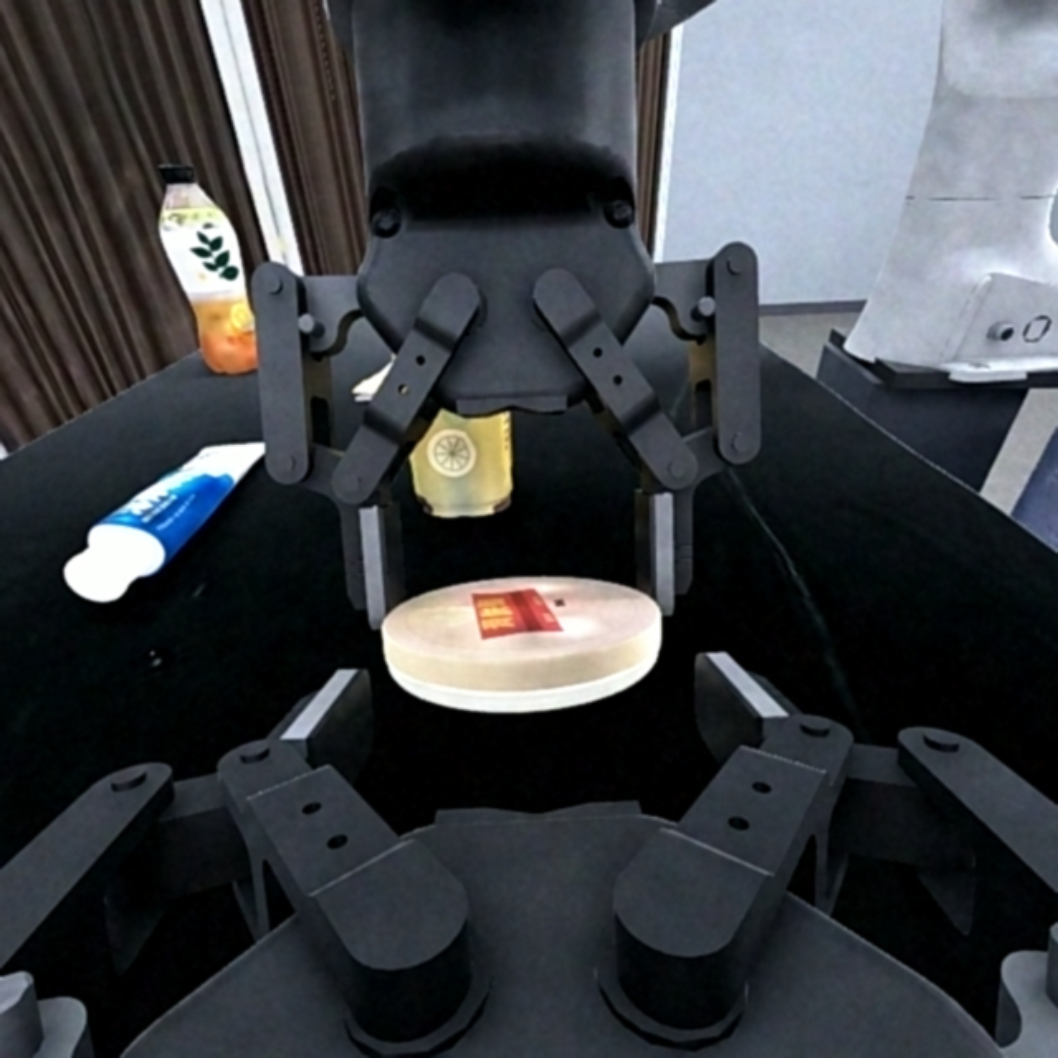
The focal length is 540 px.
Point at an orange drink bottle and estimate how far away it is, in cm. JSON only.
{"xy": [233, 349], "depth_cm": 60.5}
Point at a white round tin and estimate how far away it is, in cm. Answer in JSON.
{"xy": [501, 705], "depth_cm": 12.3}
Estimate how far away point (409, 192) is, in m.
0.135
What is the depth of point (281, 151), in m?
0.903
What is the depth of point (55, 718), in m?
0.223
